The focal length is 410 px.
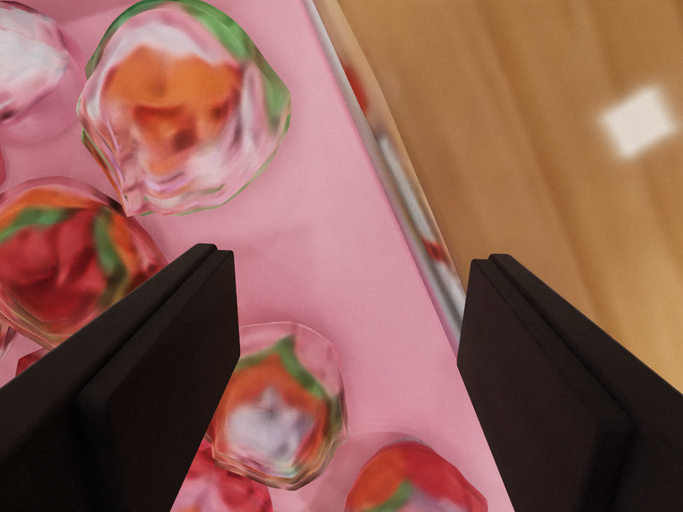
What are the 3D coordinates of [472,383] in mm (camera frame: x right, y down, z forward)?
(22, 22, 70)

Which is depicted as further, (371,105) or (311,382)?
(371,105)

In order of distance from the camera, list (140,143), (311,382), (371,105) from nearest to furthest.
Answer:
(140,143) < (311,382) < (371,105)

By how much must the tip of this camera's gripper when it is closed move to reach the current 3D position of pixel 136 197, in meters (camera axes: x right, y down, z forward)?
(-0.058, -0.026, 0.037)

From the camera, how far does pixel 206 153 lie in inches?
4.24

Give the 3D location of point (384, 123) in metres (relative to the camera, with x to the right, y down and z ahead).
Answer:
(0.015, -0.048, 0.147)

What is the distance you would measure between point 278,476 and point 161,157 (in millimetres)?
98

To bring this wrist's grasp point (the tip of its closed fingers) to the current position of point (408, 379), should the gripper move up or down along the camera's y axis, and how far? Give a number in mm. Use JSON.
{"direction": "down", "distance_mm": 39}

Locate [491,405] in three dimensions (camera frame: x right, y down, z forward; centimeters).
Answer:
(2.2, 2.2, 6.0)

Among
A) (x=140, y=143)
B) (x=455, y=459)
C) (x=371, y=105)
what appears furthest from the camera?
(x=455, y=459)

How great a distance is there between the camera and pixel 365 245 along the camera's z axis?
150 mm

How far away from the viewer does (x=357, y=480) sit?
0.151m

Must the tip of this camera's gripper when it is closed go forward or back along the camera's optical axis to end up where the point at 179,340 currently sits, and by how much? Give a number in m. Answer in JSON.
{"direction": "back", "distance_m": 0.026}

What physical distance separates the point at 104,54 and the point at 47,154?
68mm

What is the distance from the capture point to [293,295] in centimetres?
15.6

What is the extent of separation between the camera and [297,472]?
0.124 m

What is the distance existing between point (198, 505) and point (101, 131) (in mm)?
122

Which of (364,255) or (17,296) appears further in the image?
(364,255)

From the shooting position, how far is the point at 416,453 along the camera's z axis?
0.155 meters

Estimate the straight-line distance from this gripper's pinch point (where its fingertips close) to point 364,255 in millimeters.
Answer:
74

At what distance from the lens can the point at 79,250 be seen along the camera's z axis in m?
0.119

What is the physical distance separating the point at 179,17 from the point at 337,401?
11.7 cm

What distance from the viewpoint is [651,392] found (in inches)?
1.48

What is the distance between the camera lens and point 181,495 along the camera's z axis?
142 mm

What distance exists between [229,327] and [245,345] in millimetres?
60

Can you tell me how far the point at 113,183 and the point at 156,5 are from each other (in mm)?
48

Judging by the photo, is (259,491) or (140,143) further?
(259,491)
